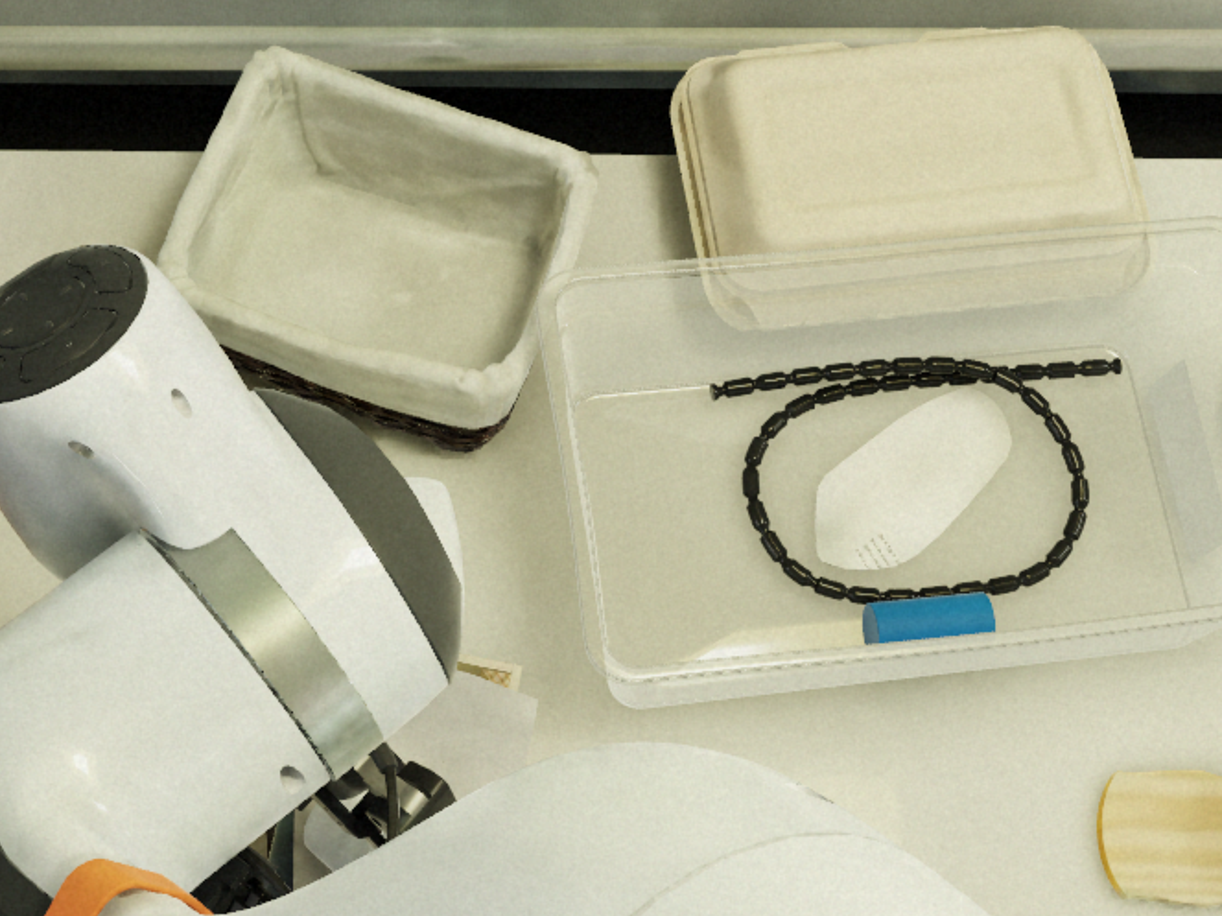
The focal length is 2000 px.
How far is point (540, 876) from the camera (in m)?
0.38
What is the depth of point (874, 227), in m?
1.00
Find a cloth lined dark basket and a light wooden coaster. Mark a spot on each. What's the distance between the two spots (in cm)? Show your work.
Cloth lined dark basket: pixel (303, 199), depth ≈ 105.7 cm
Light wooden coaster: pixel (1169, 832), depth ≈ 97.4 cm
Gap across the image ≈ 53.7 cm
Depth gap = 105.7 - 97.4 = 8.3 cm
Straight-line distance = sqrt(gap across the image^2 + depth gap^2) = sqrt(53.7^2 + 8.3^2) = 54.3 cm
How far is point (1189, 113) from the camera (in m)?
1.35
